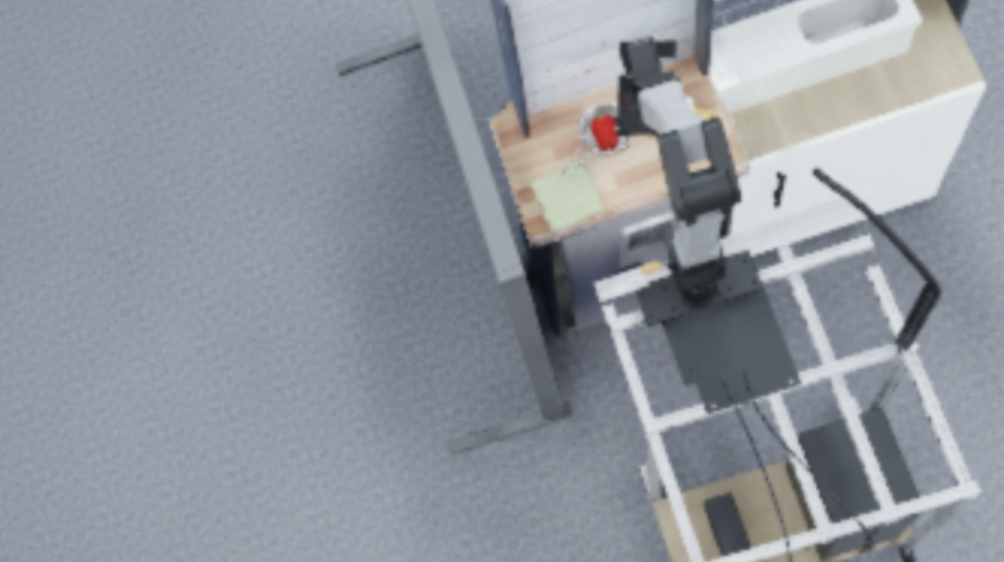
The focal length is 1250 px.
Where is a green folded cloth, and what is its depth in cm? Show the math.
Location: (567, 200)
Edge pixels: (541, 208), (595, 184)
Size in pixels = √((595 - 541)² + (208 - 184)²) = 59 px
Real size ≈ 10.4 cm
Distance from the camera = focal length · real size / size in pixels = 1250 · 10.4 / 59 = 220.3 cm
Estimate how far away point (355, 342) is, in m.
2.908
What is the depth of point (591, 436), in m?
2.740
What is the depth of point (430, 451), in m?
2.804
